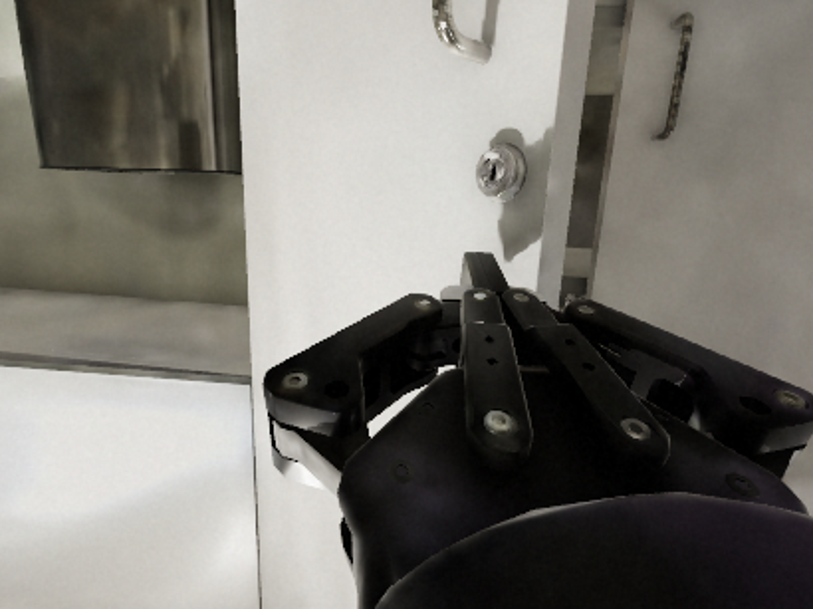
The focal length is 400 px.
Input: Approach-axis distance from fingertips to the spot at pixel (x=764, y=6), please.
Output: 28.3 cm
Input: am I lined up on the spot at pixel (x=383, y=189) to within 2 cm
Output: no
Input: Estimate the left/right move needed to align the gripper with the spot at pixel (x=764, y=6).
Output: right: 29.4 cm
Input: Does aligning the hand with the spot at pixel (x=748, y=100) involve moving right?
Output: yes
Input: Distance the end effector must still advance to come level with the spot at pixel (x=748, y=100)?
Output: 26.4 cm
